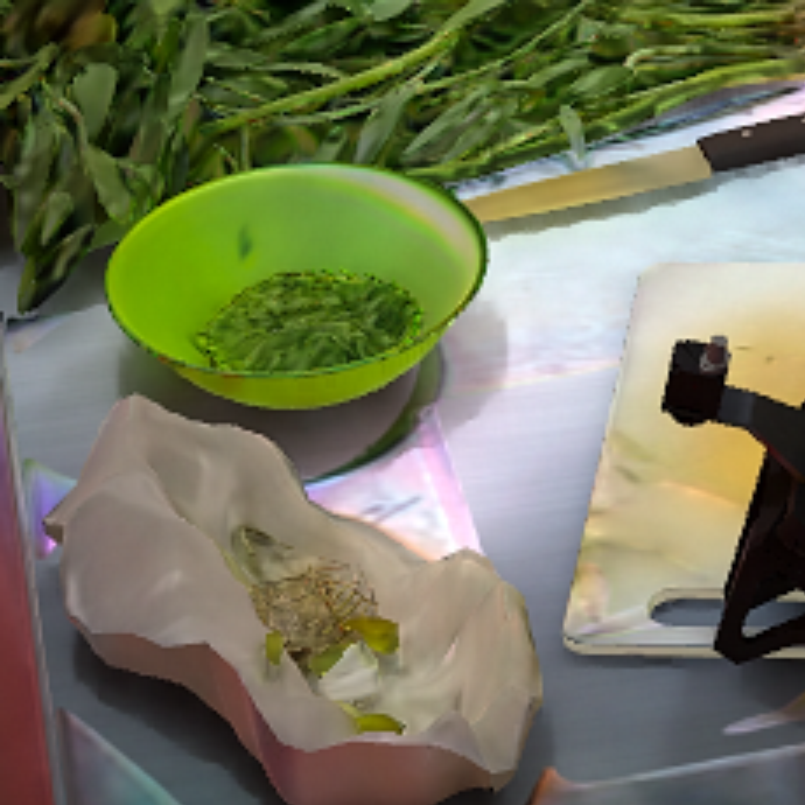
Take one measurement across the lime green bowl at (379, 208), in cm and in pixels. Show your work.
Real size ≈ 18.0 cm
Edges: (105, 285), (482, 285)
Apparent size = 482 − 105 = 377 px
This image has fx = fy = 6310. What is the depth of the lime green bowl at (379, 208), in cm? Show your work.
Distance = focal length × real size ÷ apparent size = 6310 × 18.0 ÷ 377 = 301.3 cm
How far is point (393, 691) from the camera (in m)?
2.813
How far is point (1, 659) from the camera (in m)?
2.707
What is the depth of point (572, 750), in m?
2.775
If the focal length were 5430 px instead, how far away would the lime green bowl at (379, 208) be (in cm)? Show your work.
Distance = focal length × real size ÷ apparent size = 5430 × 18.0 ÷ 377 = 259.3 cm
